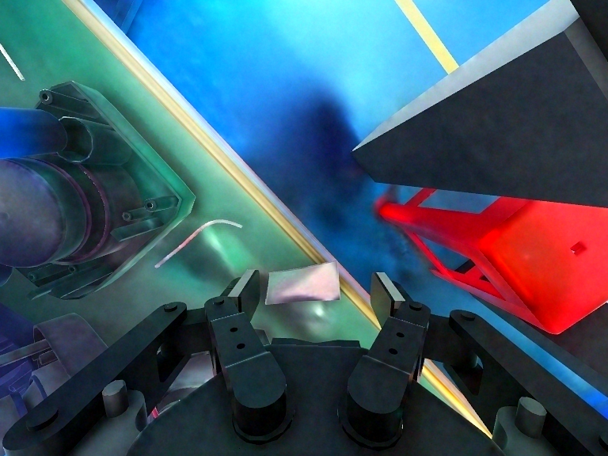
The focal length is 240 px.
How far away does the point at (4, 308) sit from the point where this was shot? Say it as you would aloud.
Seventeen centimetres

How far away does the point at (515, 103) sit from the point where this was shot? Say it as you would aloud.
Nineteen centimetres

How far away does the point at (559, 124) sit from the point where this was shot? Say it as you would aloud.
Seventeen centimetres

